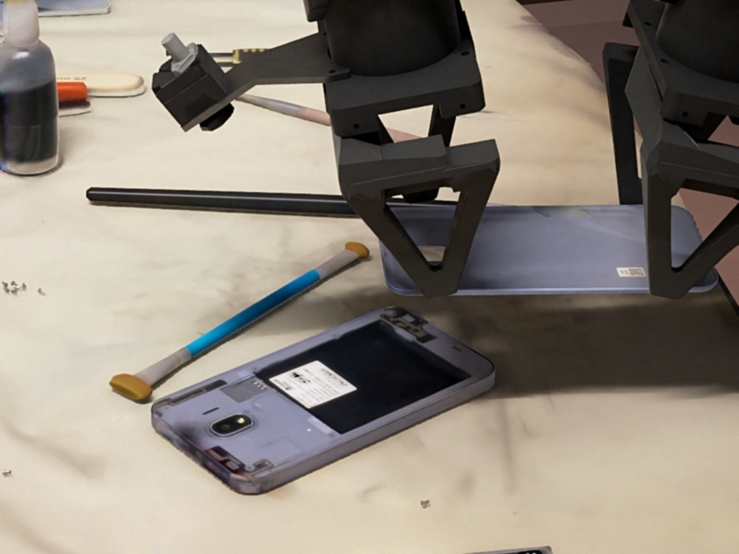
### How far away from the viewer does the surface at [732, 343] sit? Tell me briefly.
106.5 cm.

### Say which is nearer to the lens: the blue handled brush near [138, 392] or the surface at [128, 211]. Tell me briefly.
The closer one is the blue handled brush near [138, 392].

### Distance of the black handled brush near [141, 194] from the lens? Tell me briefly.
The camera is 116.0 cm from the black handled brush near [141, 194].

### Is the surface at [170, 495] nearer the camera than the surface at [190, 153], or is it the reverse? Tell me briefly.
The surface at [170, 495] is closer to the camera.

